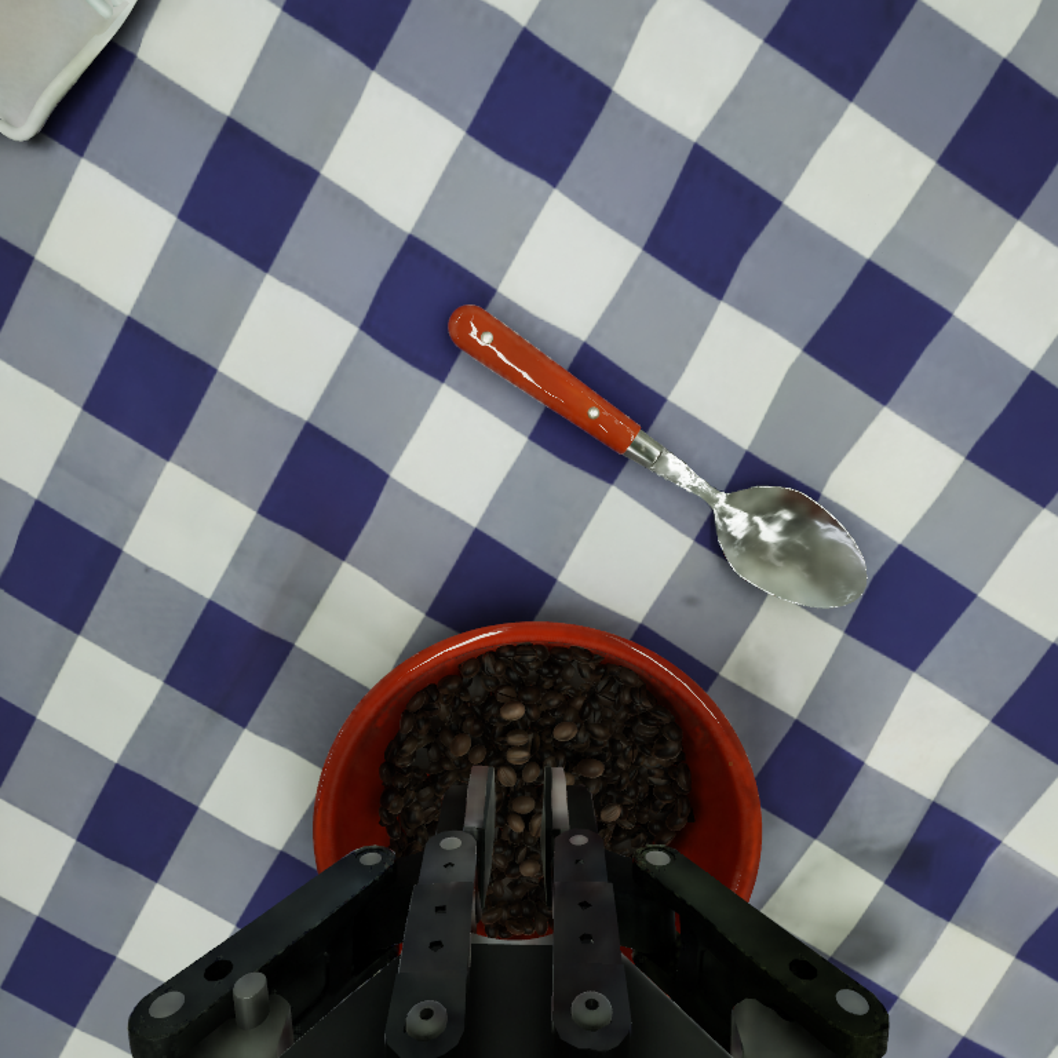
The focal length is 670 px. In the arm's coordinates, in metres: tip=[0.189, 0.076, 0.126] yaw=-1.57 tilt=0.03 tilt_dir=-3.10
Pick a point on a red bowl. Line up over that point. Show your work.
Red bowl: pixel (362, 747)
Going straight down, the gripper lands at: (520, 711)
Gap right in the picture ≈ -0.058 m
Gap up in the picture ≈ -0.006 m
Picture right, in the arm's axes = (cos(yaw), sin(yaw)) = (cos(-1.57), sin(-1.57)) = (0.001, -1.000)
Picture up, in the arm's axes = (-sin(yaw), cos(yaw)) = (1.000, 0.001)
Move = gap right * picture right + gap up * picture up = -0.058 * (0.001, -1.000) + (-0.006) * (1.000, 0.001) = (-0.006, 0.058) m
New position = tip + move = (0.189, 0.076) + (-0.006, 0.058) = (0.183, 0.134) m
Length of the move = sqrt((-0.006)^2 + 0.058^2) = 0.058 m
Lined up already (within 0.02 m)? 0.058 >= 0.02, so no
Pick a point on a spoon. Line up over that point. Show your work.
Spoon: pixel (777, 555)
Going straight down, the gripper lands at: (520, 711)
Gap right in the picture ≈ 0.106 m
Gap up in the picture ≈ 0.060 m
Picture right, in the arm's axes = (cos(yaw), sin(yaw)) = (cos(-1.57), sin(-1.57)) = (0.001, -1.000)
Picture up, in the arm's axes = (-sin(yaw), cos(yaw)) = (1.000, 0.001)
Move = gap right * picture right + gap up * picture up = 0.106 * (0.001, -1.000) + 0.060 * (1.000, 0.001) = (0.060, -0.106) m
New position = tip + move = (0.189, 0.076) + (0.060, -0.106) = (0.249, -0.030) m
Length of the move = sqrt(0.060^2 + (-0.106)^2) = 0.122 m
Lined up already (within 0.02 m)? 0.122 >= 0.02, so no
